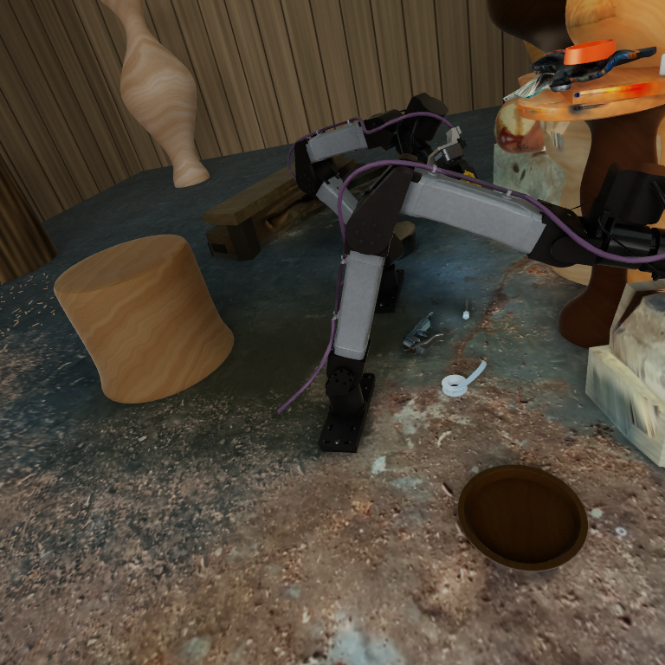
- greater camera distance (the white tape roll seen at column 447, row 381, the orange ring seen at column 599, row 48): white tape roll
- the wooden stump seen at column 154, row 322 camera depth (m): 1.020
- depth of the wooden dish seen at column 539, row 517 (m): 0.638
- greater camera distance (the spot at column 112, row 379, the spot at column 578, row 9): spot at column 112, row 379
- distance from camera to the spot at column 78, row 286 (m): 0.994
